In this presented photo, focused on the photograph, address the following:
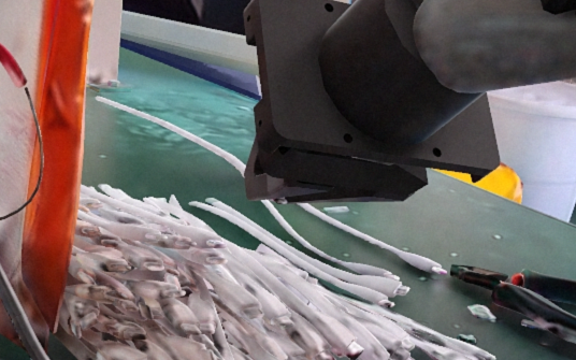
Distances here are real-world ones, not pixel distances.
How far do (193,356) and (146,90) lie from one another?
25.98 inches

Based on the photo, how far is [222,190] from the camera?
819 mm

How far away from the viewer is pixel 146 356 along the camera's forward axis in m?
0.474

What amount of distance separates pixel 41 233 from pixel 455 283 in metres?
0.294

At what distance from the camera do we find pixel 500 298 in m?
0.664

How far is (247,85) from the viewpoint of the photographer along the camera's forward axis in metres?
2.185

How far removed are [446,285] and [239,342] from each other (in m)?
0.230

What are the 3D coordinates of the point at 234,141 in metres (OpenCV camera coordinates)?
(-0.045, -0.033, 0.966)

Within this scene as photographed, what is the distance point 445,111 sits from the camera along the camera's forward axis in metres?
0.409

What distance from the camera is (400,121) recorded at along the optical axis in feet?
1.356

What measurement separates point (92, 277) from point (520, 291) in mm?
273

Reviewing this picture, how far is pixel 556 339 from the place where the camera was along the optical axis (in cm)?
63.6

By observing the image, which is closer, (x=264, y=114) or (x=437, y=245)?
(x=264, y=114)

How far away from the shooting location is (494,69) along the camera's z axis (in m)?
0.376

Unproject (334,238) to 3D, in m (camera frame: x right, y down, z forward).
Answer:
(0.031, 0.038, 0.752)

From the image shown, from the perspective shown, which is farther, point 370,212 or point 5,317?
point 370,212

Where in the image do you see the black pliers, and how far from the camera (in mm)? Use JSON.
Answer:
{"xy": [530, 301], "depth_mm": 651}
